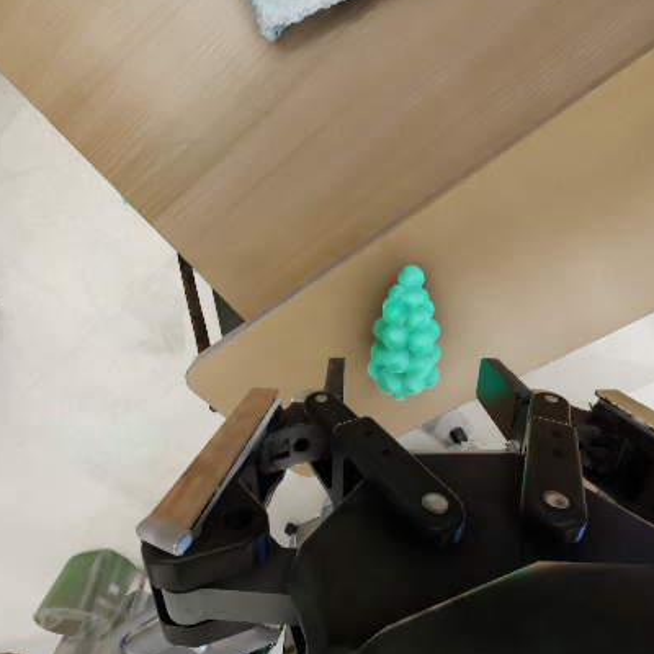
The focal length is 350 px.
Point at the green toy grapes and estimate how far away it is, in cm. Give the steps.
Pixel: (403, 373)
Opposite edges: (401, 400), (410, 265)
Apparent size = √((410 − 401)² + (400 − 265)²) = 135 px
Physical size ≈ 8.5 cm
Distance = focal length × physical size / apparent size = 350 × 8.5 / 135 = 22.0 cm
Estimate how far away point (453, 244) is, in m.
0.20
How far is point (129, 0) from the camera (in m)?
0.24
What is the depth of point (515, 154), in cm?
17.8
